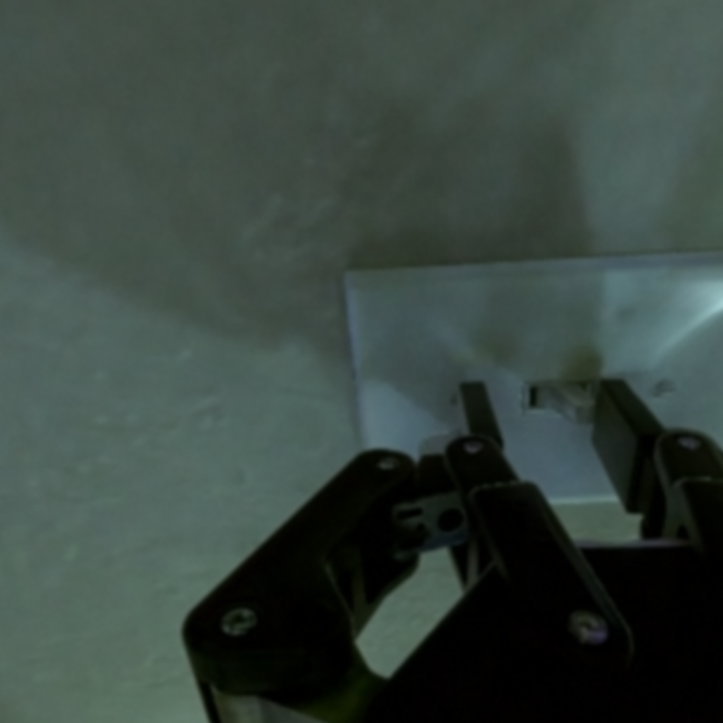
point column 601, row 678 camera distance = 2.5 in
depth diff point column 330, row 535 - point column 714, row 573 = 0.8 in
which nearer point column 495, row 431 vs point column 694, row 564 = point column 694, row 564
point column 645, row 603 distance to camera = 3.1 in
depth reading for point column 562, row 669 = 2.5 in
